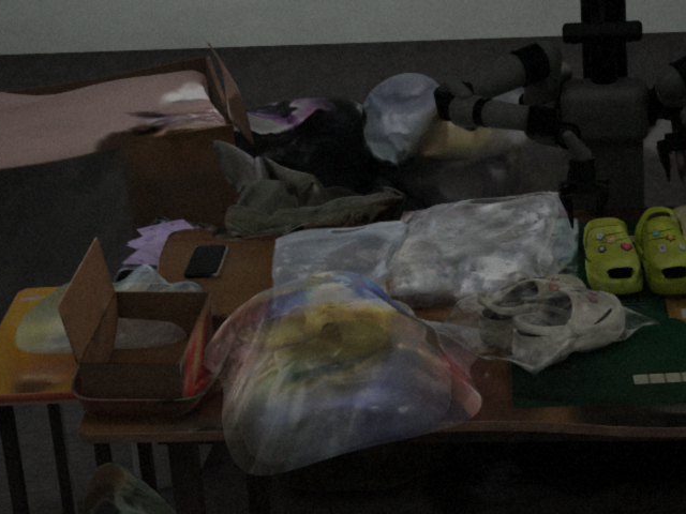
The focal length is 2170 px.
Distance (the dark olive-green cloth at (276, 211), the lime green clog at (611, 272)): 2.9 feet
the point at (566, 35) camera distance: 16.0 feet
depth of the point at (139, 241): 17.3 feet
